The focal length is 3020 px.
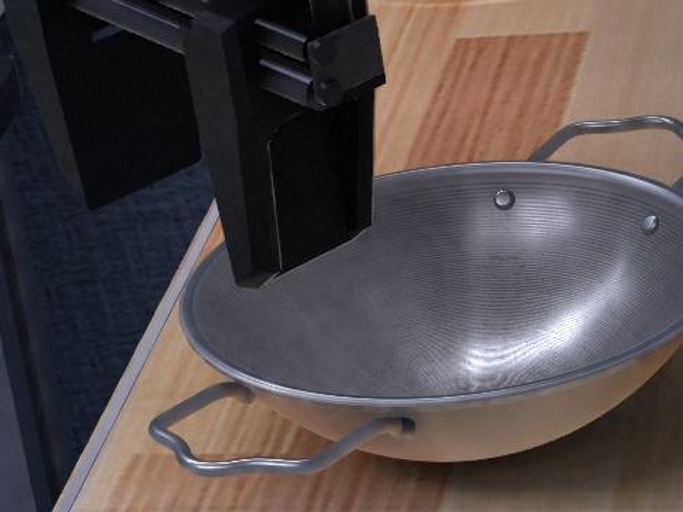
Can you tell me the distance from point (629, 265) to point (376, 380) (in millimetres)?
53

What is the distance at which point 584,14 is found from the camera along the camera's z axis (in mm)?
728

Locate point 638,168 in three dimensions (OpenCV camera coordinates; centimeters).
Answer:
(6.4, -1.9, 65.0)

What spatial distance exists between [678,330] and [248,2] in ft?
0.32

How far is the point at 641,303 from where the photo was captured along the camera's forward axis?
0.57 m

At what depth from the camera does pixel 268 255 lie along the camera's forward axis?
1.643 ft

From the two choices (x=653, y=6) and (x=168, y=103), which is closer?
(x=168, y=103)

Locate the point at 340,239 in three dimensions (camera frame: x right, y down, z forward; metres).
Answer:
(0.000, -0.003, 0.515)

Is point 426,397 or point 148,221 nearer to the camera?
point 426,397

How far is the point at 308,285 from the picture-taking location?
22.92 inches

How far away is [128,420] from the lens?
0.58 metres

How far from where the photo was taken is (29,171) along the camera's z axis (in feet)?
3.30

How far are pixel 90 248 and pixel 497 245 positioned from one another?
440mm

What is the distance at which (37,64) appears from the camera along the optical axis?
53.3cm

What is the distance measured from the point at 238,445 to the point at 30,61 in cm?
8.6

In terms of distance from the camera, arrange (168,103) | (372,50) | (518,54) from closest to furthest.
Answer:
(372,50) → (168,103) → (518,54)

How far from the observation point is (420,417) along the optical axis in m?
0.51
